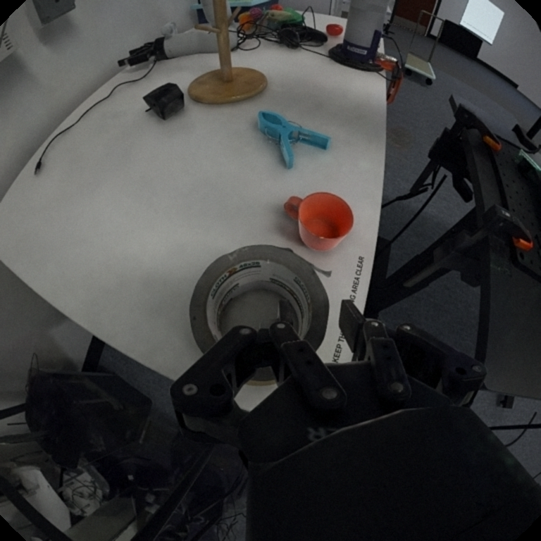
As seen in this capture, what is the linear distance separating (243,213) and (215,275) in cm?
13.0

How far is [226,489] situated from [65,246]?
96.6 centimetres

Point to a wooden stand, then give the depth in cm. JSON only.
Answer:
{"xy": [253, 82], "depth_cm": 39.4}

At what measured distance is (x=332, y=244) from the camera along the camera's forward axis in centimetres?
24.7

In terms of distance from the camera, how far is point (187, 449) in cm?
75.1

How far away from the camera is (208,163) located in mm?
325

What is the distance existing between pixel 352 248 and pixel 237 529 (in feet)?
3.86

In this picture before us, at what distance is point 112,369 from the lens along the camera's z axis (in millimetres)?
883

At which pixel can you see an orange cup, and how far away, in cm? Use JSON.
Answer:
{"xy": [331, 212], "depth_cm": 27.4}

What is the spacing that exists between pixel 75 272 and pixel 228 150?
277 mm

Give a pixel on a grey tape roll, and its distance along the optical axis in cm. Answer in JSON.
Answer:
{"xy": [313, 295], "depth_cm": 18.1}

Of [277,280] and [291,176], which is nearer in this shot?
[277,280]

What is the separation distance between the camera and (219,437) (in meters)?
0.07

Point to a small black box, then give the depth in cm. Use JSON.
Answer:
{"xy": [165, 103], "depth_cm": 33.9}

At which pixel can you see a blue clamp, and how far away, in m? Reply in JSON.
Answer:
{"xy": [276, 130], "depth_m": 0.325}

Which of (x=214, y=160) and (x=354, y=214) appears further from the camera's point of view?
(x=214, y=160)

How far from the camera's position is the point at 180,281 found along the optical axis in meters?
0.26

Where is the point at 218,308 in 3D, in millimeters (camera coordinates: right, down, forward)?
(-45, 33, 216)

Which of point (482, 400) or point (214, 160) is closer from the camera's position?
point (214, 160)

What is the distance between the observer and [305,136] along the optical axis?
335mm

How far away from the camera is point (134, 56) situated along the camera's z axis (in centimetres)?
43.4

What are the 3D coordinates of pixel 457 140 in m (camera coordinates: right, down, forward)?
(0.341, -0.237, 0.325)
